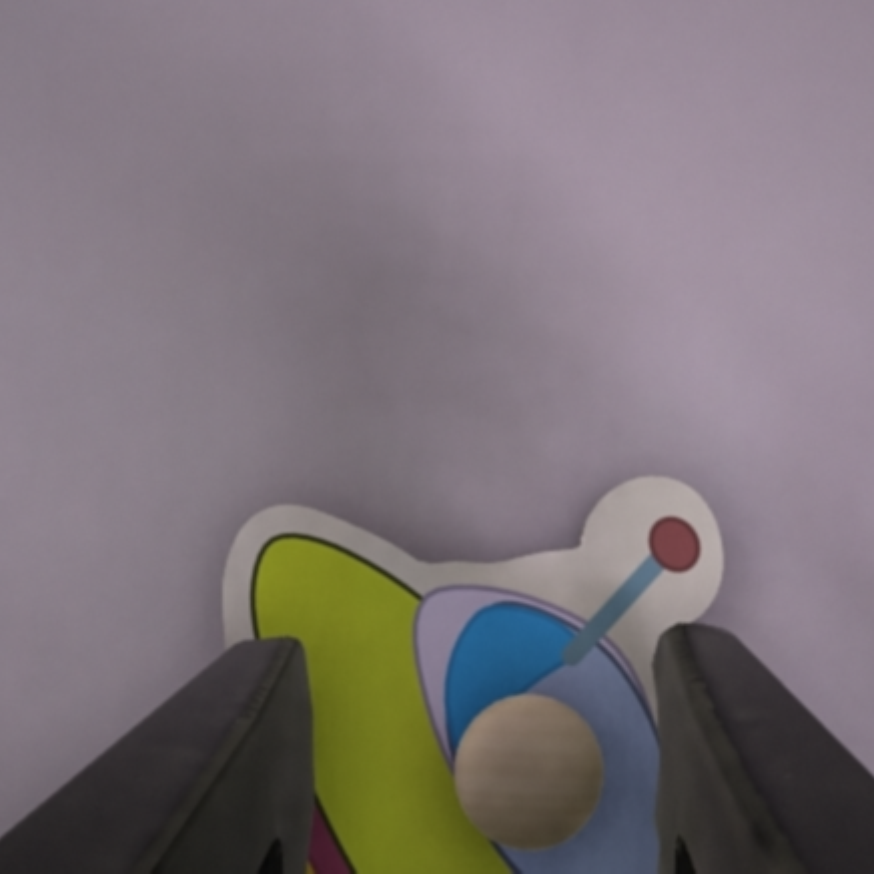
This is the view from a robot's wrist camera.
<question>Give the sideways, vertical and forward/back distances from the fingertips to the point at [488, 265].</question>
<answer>0.0 inches to the right / 0.6 inches up / 1.8 inches forward</answer>
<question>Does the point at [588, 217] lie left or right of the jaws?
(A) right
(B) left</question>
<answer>A</answer>
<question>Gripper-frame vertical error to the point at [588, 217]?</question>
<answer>0.8 inches up</answer>
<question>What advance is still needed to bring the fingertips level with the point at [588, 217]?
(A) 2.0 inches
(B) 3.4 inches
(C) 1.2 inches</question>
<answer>A</answer>
